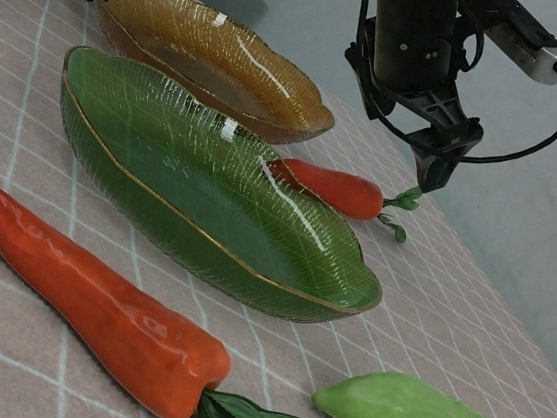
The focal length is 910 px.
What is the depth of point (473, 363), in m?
0.722
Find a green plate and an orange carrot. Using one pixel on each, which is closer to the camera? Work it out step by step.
Green plate: at (210, 194), depth ≈ 63.8 cm
Orange carrot: at (99, 296), depth ≈ 37.9 cm
Depths: 37.9 < 63.8
Closer: orange carrot
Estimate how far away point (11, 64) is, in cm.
60.4
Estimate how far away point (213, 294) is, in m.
0.520
